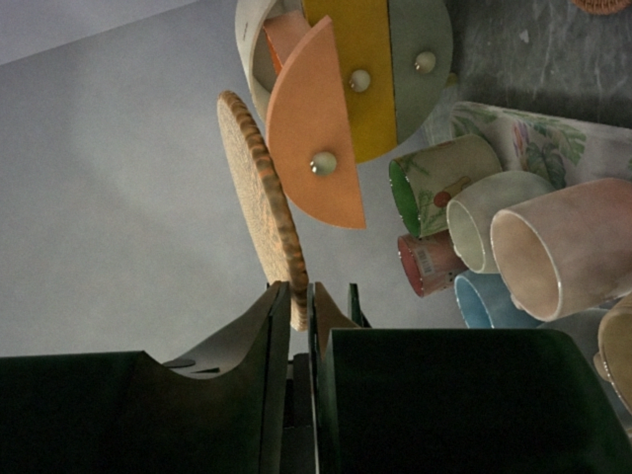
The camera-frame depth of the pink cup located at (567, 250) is 10.2 inches.
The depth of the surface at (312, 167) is 14.4 inches.
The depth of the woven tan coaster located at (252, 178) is 6.0 inches.
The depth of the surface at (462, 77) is 19.8 inches.
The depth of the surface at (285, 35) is 15.5 inches.
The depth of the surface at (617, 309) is 8.6 inches.
